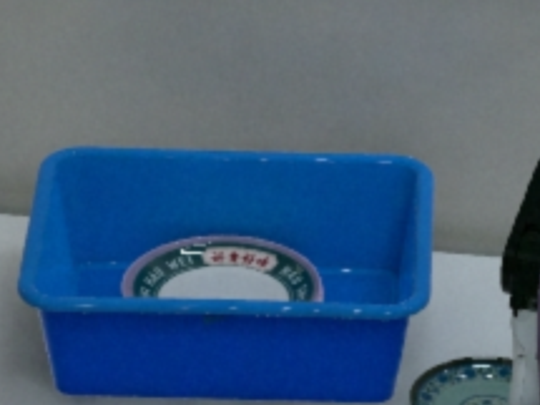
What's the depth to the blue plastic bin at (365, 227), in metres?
approx. 4.57 m
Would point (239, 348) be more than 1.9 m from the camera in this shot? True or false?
true
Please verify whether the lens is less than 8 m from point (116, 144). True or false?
true
